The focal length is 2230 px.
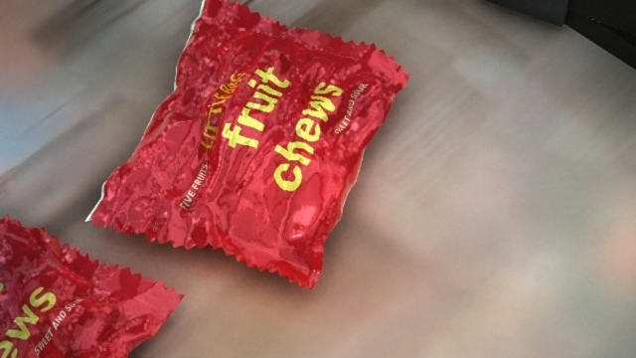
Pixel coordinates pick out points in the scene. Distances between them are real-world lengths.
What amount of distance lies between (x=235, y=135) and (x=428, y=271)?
0.06 meters

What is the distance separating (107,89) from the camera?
1.806 feet

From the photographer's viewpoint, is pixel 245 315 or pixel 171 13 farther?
pixel 171 13

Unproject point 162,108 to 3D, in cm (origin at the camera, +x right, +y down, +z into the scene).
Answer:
(-3.7, -1.7, 53.3)

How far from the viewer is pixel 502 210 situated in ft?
1.75

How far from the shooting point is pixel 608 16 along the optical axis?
1.835 ft

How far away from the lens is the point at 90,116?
1.787 ft

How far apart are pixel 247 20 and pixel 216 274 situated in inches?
2.91

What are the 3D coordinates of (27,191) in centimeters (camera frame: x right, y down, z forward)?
(-6.9, 0.3, 52.8)

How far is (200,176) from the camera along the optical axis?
20.33 inches

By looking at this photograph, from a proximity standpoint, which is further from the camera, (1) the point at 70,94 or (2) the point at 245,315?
(1) the point at 70,94

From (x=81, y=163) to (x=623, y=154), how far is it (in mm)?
132

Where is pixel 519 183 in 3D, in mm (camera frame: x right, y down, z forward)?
(49, 1, 540)

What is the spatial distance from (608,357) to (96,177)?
5.05 inches

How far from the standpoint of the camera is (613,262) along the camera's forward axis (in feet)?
1.73

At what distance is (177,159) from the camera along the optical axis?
51.8cm

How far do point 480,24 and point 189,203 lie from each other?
0.339 ft

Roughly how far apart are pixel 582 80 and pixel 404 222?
2.64 inches

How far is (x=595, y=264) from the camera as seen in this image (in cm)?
52.6

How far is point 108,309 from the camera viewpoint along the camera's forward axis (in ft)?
1.62

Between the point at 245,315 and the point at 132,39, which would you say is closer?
the point at 245,315
